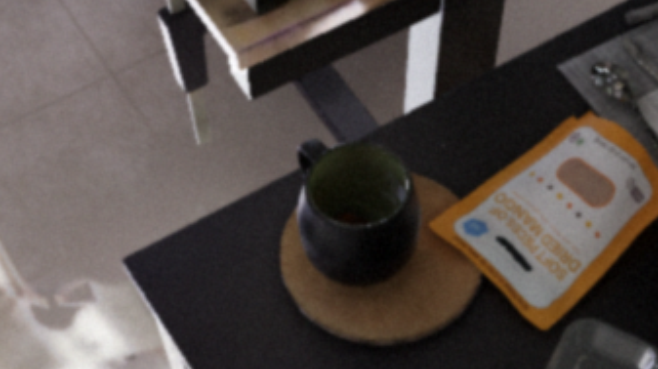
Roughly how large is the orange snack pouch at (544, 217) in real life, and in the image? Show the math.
Real size ≈ 18.4 cm
Endpoints: (488, 278), (626, 131)
Size in pixels = √((626 − 488)² + (278 − 131)²) = 202 px
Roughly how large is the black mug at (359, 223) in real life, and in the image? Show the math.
Real size ≈ 12.4 cm
Endpoints: (359, 140), (359, 288)
Size in pixels = 288 − 140 = 148 px
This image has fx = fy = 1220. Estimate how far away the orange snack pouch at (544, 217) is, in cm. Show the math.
Distance from the camera = focal length × real size ÷ size in pixels = 1220 × 18.4 ÷ 202 = 111.1 cm
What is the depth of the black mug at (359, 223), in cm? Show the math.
Distance from the camera = focal length × real size ÷ size in pixels = 1220 × 12.4 ÷ 148 = 102.2 cm
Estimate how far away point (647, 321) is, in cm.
106.3
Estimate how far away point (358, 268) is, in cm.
100.5
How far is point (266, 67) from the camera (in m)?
1.297
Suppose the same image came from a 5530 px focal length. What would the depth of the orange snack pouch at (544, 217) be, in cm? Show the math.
Distance from the camera = focal length × real size ÷ size in pixels = 5530 × 18.4 ÷ 202 = 503.7 cm
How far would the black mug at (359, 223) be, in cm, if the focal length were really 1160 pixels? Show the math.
Distance from the camera = focal length × real size ÷ size in pixels = 1160 × 12.4 ÷ 148 = 97.2 cm
